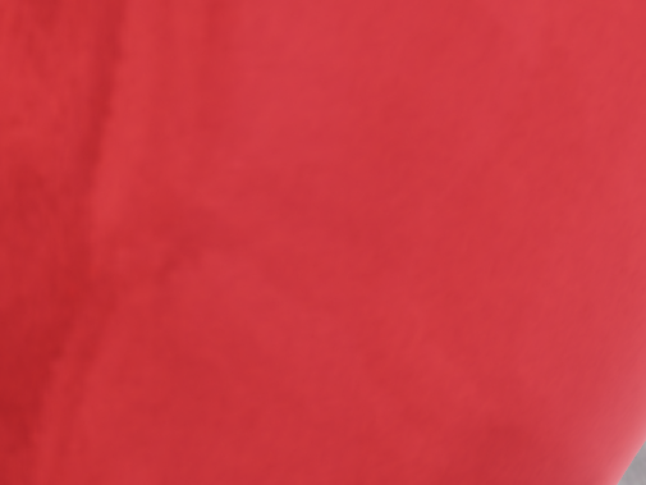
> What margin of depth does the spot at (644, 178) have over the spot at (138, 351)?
2.3 centimeters
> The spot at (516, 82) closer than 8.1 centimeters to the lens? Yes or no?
no
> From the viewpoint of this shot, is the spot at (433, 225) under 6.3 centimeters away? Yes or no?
no
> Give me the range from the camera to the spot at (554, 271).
12.1 centimeters
